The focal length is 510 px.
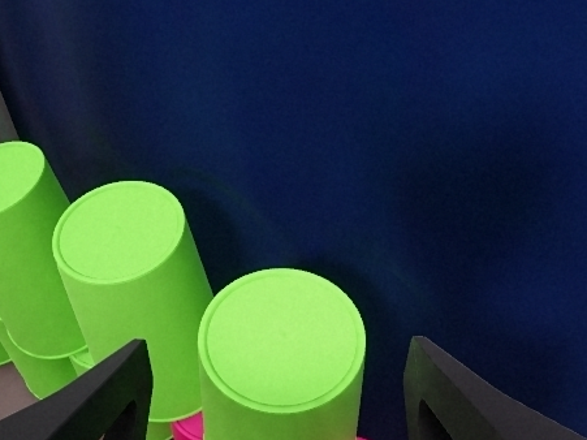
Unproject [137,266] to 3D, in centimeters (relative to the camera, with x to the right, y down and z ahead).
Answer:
(-4.4, 1.3, 13.7)

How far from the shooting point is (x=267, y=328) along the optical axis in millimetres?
125

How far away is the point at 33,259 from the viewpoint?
0.551 feet

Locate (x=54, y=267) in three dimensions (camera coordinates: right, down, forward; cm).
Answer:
(-9.1, 1.7, 17.7)

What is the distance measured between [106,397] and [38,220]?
10.3cm

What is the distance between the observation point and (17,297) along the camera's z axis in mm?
175

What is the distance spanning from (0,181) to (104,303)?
0.068 m

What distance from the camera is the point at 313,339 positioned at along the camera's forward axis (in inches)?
4.84

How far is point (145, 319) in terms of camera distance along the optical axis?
14.5cm

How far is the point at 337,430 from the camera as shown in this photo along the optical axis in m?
0.127

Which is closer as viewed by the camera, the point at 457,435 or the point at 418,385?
the point at 457,435

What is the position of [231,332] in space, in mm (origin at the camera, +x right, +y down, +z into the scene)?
(-16, 28, 124)

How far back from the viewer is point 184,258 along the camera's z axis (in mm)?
147

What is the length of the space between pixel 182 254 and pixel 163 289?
0.039ft

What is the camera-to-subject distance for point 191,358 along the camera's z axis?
0.169 meters

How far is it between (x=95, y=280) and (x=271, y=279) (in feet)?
0.160

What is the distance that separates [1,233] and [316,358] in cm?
11.6

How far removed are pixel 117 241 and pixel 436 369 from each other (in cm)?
9.8

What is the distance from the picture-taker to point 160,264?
0.451 feet
